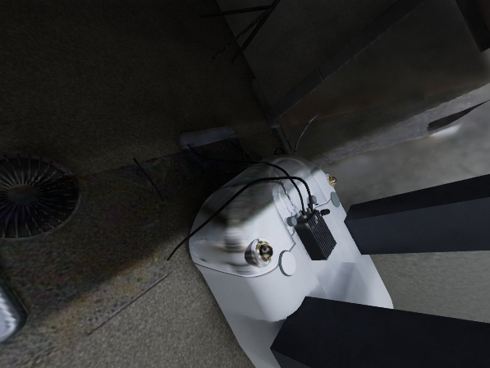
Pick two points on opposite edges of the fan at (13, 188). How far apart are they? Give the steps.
True size ≈ 20.4 cm
Endpoints: (13, 151), (13, 240)
Size in pixels = 240 − 151 = 89 px
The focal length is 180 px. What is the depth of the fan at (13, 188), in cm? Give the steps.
Depth = focal length × true size / size in pixels = 180 × 20.4 / 89 = 41.3 cm
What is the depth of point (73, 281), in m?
0.470
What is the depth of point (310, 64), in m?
1.055
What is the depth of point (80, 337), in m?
0.449
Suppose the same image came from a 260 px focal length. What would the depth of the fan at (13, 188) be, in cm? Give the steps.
Depth = focal length × true size / size in pixels = 260 × 20.4 / 89 = 59.6 cm
